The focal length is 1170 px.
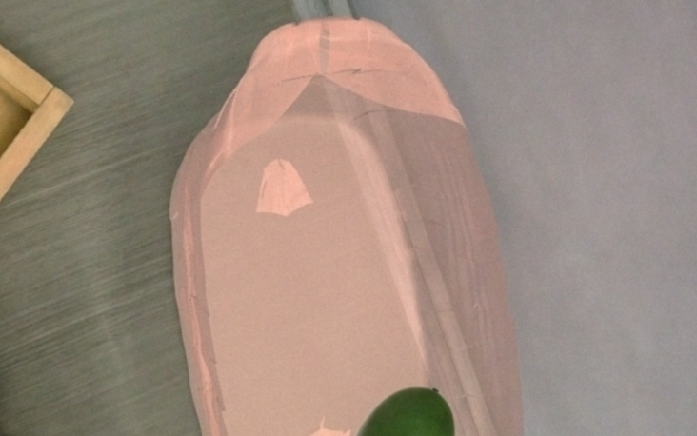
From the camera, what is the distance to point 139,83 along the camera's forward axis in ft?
2.677

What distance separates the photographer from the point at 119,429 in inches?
31.66

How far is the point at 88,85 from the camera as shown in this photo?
80.4 cm

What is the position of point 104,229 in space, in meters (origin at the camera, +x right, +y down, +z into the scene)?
(-0.169, 0.008, 0.805)

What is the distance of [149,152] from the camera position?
817mm

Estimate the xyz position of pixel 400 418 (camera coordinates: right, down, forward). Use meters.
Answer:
(0.035, 0.138, 0.809)

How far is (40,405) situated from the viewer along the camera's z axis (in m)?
0.787

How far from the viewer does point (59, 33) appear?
799 millimetres

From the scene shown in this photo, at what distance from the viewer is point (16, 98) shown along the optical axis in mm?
769

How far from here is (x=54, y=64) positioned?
0.797m

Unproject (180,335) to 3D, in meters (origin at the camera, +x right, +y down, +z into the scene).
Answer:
(-0.118, 0.083, 0.820)

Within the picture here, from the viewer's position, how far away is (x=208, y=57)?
32.79 inches

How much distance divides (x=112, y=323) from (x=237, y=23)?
23.1 centimetres
